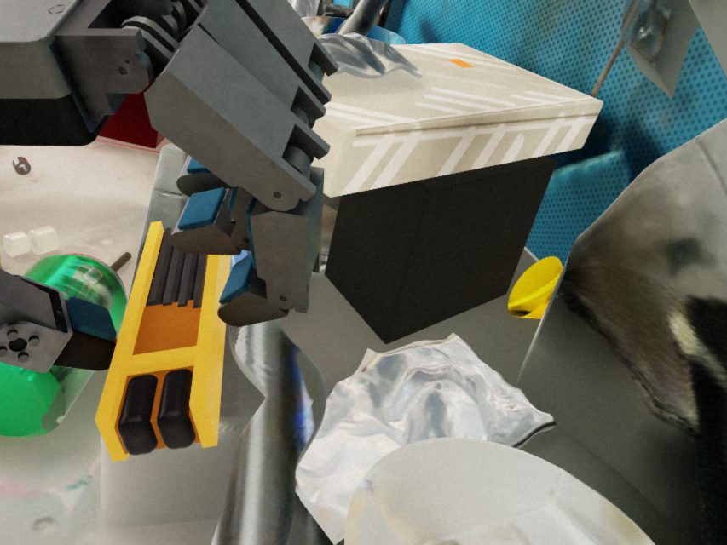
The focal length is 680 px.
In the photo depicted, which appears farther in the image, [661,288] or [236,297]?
[661,288]

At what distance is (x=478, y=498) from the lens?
12.03 inches

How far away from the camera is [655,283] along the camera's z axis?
0.37 m

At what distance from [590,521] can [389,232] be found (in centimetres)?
22.1

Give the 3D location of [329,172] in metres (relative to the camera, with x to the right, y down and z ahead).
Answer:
(-0.018, -0.054, 0.369)

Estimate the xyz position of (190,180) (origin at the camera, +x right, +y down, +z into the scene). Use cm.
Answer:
(-8.1, -4.3, 31.9)

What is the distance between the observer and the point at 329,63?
0.29 meters

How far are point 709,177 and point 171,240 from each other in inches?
11.40

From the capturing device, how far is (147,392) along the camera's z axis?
0.831 feet

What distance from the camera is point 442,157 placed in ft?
1.38

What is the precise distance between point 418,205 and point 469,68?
15.8cm

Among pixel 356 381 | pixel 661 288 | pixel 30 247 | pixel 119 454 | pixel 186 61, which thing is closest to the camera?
pixel 186 61

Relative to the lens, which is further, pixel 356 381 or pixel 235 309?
pixel 356 381

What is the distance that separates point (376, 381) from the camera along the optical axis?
41.8cm

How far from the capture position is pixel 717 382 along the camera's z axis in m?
0.35

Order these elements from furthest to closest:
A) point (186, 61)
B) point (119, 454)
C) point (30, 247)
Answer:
point (30, 247) > point (119, 454) > point (186, 61)

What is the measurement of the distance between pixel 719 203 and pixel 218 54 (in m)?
0.28

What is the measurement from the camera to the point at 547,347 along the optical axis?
434mm

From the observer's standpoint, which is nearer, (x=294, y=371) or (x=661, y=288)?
(x=294, y=371)

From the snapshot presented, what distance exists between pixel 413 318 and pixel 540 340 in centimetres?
9.0

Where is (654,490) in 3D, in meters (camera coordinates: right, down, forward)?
(0.167, 0.125, 0.394)

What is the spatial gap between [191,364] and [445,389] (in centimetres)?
19.7

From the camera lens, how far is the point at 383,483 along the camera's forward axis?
11.47 inches
